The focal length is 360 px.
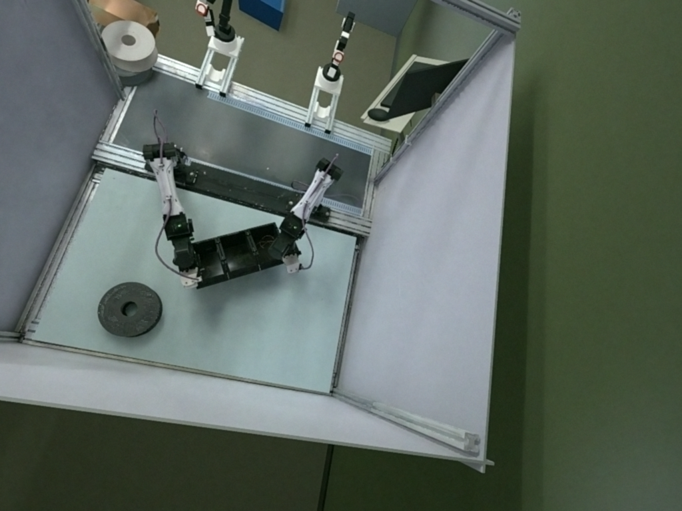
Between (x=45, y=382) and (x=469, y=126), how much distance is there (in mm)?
1157

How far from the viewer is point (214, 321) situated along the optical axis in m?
1.445

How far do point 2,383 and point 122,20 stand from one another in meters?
1.580

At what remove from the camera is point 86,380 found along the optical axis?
736mm

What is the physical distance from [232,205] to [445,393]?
1.186 meters

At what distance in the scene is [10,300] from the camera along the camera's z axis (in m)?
1.225

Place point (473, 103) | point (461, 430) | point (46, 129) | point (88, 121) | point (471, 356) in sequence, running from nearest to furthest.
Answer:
point (461, 430) → point (471, 356) → point (473, 103) → point (46, 129) → point (88, 121)

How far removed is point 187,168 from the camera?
1.546 metres

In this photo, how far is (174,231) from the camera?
1.141m

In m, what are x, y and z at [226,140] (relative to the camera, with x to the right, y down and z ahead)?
(-0.531, -0.534, 1.650)

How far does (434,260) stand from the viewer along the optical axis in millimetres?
1023

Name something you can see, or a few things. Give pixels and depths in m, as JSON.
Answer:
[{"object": "white spool", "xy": [140, 50], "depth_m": 1.498}, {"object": "dark grey spool", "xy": [146, 311], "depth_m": 1.325}]

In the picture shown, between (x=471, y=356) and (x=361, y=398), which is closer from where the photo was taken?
(x=471, y=356)

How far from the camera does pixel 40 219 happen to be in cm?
127.1

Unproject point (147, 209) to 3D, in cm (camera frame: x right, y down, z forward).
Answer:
(-80.2, -19.2, 147.9)

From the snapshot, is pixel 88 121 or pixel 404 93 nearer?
pixel 404 93

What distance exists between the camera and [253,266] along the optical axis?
1399 mm

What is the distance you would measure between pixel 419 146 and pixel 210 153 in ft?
3.029
